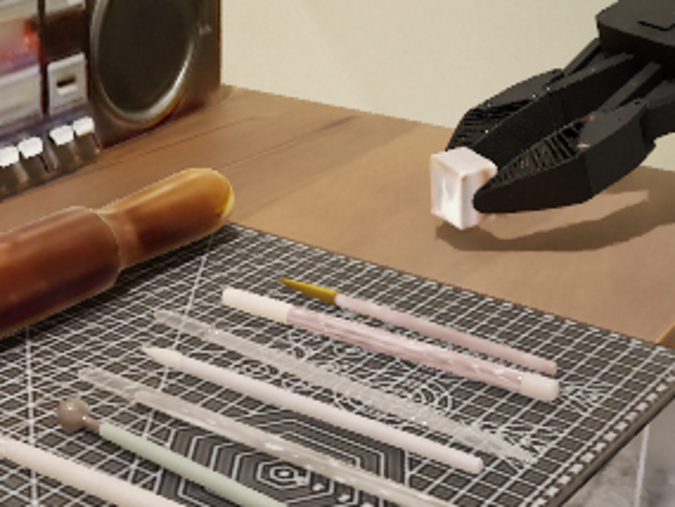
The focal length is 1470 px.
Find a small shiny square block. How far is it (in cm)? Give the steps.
Location: (448, 190)
Opposite edges: (464, 146), (464, 226)
Apparent size = 226 - 146 = 80 px
Actual size ≈ 4.1 cm
Depth = focal length × actual size / apparent size = 1470 × 4.1 / 80 = 75.3 cm
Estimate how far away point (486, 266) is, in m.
0.717
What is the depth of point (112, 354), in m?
0.617
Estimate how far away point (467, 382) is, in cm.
59.5
